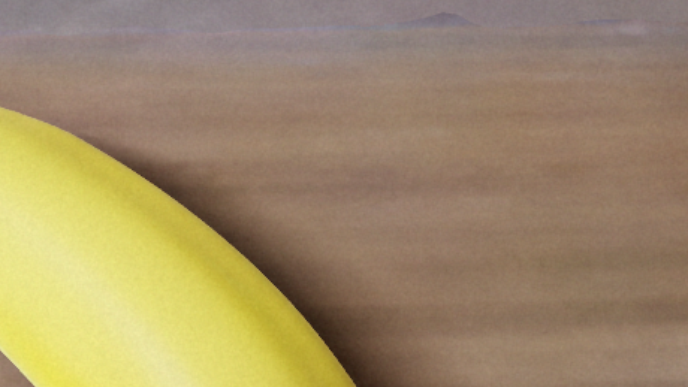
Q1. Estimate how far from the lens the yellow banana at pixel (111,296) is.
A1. 16 cm.

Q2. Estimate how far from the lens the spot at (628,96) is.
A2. 22 cm.

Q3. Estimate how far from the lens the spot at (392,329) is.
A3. 20 cm.

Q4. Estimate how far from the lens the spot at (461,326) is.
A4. 20 cm.

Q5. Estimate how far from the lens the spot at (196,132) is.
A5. 22 cm.

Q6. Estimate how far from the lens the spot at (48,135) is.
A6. 18 cm.

